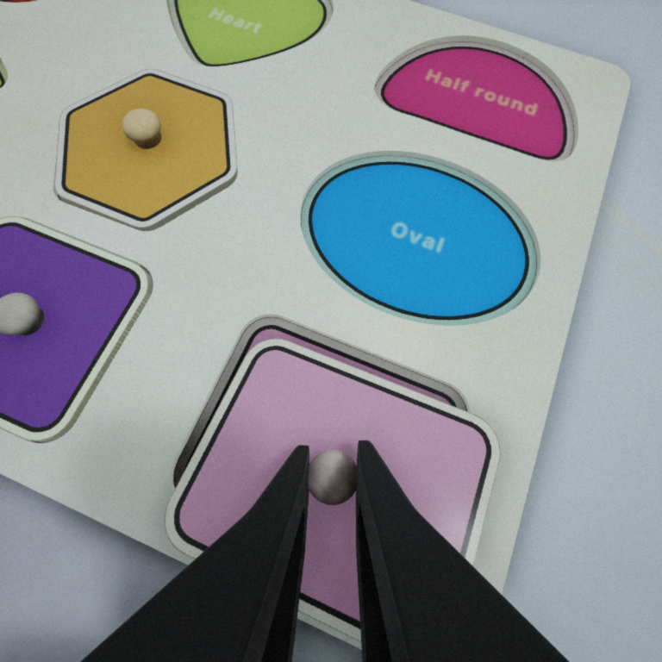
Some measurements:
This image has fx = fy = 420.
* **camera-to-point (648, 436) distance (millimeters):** 135
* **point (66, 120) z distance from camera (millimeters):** 161
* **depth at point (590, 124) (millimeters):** 167
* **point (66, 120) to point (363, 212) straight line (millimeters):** 118
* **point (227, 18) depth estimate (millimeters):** 184
